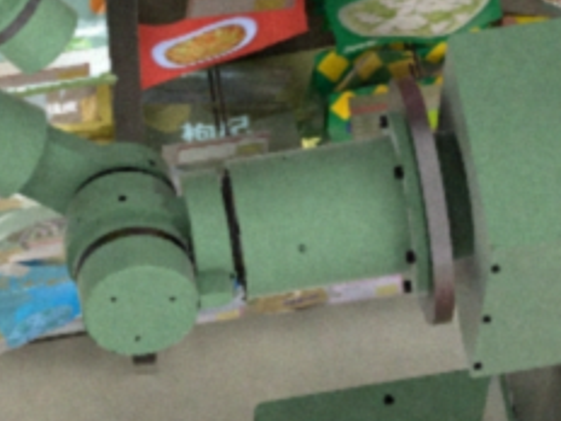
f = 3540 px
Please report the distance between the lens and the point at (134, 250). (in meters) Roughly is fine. 2.6 m.
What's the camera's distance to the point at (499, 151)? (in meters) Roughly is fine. 2.6 m.
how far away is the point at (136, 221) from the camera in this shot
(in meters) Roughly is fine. 2.6 m.
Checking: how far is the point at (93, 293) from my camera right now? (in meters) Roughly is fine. 2.6 m.
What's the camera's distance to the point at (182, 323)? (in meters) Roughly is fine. 2.6 m.
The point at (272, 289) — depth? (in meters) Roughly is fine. 2.7 m.
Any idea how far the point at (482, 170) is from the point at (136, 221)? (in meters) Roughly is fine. 0.3 m.
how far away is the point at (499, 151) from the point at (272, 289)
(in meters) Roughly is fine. 0.2 m.
